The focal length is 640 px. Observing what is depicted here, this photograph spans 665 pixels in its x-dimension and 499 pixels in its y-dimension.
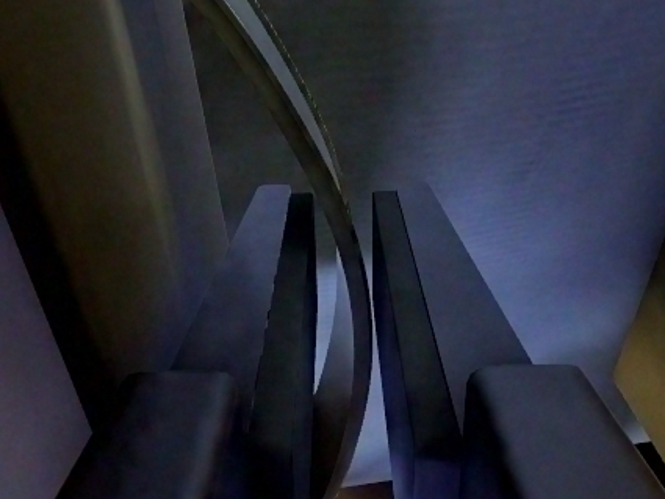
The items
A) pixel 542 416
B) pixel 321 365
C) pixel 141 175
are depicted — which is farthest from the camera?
pixel 321 365

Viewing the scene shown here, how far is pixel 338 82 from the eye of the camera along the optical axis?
0.182 metres

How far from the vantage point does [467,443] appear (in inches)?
1.55

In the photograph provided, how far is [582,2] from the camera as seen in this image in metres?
0.181

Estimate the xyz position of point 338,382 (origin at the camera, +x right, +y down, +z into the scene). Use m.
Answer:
(0.001, 0.018, 0.088)

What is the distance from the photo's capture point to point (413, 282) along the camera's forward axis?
0.061 metres

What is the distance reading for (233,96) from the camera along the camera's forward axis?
0.179 metres

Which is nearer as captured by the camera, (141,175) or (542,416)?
(542,416)

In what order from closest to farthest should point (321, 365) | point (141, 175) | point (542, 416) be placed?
1. point (542, 416)
2. point (141, 175)
3. point (321, 365)

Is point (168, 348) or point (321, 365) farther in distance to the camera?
point (321, 365)

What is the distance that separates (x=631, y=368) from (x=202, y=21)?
0.878 ft

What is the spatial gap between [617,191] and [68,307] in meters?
0.241

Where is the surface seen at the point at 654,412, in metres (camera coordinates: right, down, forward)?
(0.153, 0.077, 0.307)

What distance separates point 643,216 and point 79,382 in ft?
0.851

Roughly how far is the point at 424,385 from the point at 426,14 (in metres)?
0.148

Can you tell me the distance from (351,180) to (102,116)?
16.7cm

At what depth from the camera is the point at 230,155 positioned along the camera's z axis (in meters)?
0.193

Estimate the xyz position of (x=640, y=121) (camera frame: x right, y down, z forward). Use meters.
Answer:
(0.106, -0.044, 0.218)

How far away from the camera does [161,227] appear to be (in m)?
0.061

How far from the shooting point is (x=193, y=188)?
0.082 meters

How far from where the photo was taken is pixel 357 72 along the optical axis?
7.15 inches

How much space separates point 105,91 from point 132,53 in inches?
0.45

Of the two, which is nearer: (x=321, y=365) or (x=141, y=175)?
(x=141, y=175)
